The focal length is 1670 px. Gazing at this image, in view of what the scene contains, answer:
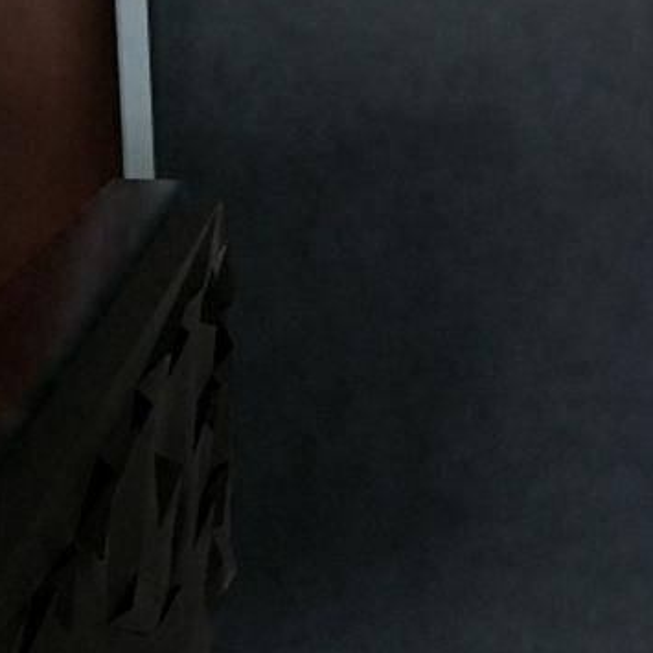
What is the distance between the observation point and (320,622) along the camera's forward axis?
0.161 m

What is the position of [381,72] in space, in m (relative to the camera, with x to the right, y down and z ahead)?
(0.005, -0.022, 0.145)

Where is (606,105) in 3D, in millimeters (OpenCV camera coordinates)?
(25, -20, 149)

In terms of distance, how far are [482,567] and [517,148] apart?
0.137 feet

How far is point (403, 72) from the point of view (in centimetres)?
14.5

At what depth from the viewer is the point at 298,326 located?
151 millimetres

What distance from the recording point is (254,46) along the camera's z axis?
0.468 feet

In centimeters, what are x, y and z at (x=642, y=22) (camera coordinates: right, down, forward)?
(2.8, -2.7, 14.6)

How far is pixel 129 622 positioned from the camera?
0.216 feet

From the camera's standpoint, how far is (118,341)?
0.067 metres

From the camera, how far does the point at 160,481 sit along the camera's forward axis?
7.1cm

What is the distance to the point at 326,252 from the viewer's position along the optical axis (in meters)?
0.150

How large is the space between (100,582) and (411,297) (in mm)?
95

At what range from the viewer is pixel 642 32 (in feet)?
0.481
